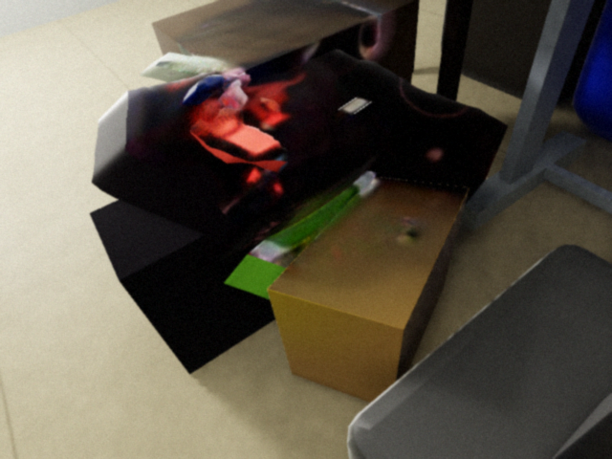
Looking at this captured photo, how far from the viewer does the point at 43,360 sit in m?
1.046

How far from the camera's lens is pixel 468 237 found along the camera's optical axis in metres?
1.162

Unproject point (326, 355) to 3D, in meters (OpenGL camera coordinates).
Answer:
(0.040, -0.244, -0.792)

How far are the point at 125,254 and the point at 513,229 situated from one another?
1010mm

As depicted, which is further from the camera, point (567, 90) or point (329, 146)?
point (567, 90)

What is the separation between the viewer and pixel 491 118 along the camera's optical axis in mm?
814

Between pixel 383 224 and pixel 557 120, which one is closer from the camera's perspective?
pixel 383 224

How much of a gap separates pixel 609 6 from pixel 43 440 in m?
1.831

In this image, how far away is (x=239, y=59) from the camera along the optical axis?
88.4cm

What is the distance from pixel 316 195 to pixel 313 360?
34.6 centimetres

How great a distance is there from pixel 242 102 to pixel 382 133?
284 mm

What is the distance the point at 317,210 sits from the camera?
32.08 inches

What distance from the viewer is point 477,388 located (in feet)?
2.053

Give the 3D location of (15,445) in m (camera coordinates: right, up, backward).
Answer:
(-0.644, -0.479, -0.906)

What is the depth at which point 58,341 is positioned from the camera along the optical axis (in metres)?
1.078

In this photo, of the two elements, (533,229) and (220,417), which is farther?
(533,229)

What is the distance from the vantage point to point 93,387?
979mm
